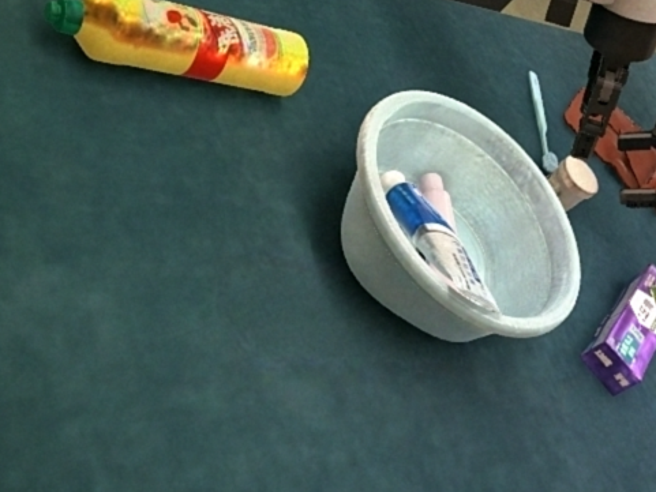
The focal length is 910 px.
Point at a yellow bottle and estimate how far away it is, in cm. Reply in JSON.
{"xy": [123, 36], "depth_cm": 71.9}
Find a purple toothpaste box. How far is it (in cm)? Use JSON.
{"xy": [608, 355], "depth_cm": 94.0}
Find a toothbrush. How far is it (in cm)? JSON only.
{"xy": [547, 161], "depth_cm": 112.1}
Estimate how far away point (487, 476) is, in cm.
77.9
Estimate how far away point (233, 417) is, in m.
0.650
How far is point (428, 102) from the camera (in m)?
0.868
